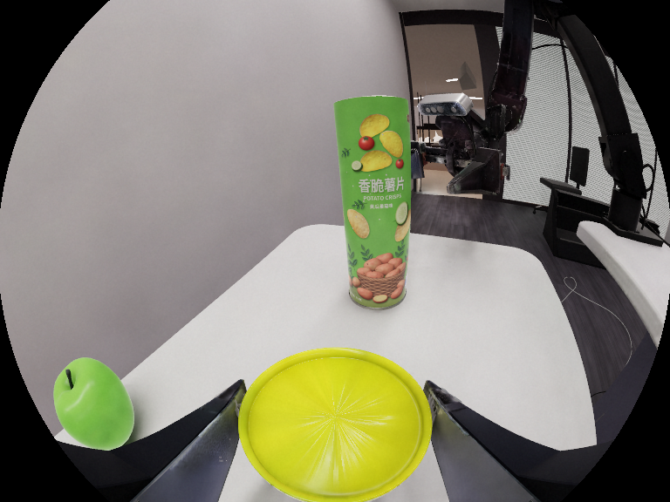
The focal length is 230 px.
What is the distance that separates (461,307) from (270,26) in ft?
3.416

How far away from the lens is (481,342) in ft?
0.588

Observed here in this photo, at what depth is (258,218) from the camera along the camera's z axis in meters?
0.758

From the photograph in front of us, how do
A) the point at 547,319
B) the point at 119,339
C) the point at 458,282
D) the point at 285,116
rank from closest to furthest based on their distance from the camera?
the point at 547,319 < the point at 458,282 < the point at 119,339 < the point at 285,116

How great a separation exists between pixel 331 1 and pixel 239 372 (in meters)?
1.697

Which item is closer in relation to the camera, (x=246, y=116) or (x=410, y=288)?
(x=410, y=288)

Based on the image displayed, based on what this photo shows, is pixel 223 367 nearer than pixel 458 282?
Yes

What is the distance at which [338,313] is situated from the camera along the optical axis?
0.244m

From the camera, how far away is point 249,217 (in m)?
0.719

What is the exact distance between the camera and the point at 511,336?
174mm

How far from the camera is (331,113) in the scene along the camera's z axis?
1044 mm

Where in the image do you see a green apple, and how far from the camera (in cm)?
(114, 390), 9.7 cm

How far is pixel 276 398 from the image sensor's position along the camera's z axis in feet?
0.257

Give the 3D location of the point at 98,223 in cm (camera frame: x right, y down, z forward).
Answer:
(-50.3, -5.8, 30.7)

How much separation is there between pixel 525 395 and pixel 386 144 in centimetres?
23.6

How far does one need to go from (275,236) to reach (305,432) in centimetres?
82.0

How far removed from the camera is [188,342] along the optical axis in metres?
0.209

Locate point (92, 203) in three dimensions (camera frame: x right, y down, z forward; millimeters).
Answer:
(-506, -99, 288)
